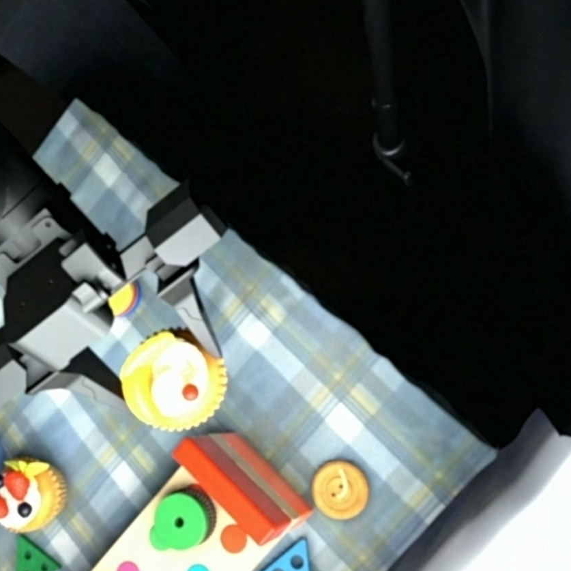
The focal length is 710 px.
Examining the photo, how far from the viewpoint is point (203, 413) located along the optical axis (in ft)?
1.490

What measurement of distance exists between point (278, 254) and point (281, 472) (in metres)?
0.864

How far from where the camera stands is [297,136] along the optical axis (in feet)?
4.801

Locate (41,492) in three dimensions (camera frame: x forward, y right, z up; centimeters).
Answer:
(60.9, -21.6, -18.3)

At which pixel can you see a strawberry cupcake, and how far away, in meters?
(22, 509), 0.590 meters

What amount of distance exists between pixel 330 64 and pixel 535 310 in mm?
627

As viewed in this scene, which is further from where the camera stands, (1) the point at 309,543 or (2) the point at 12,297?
(1) the point at 309,543

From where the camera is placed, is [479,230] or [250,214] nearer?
[479,230]

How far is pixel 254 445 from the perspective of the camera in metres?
0.608

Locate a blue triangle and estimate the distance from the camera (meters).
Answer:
(284, 563), 0.573 meters

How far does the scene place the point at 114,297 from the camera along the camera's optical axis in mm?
642

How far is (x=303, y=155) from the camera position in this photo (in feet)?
4.767

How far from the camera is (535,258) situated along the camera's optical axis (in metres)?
1.297

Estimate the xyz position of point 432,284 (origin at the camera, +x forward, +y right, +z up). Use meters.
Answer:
(1.338, 0.271, 0.000)

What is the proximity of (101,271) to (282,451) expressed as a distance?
303mm

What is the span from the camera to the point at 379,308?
1.358m

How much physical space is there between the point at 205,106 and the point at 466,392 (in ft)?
2.196

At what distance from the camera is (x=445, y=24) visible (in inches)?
55.80

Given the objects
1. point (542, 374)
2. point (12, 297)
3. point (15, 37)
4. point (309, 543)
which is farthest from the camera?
point (542, 374)
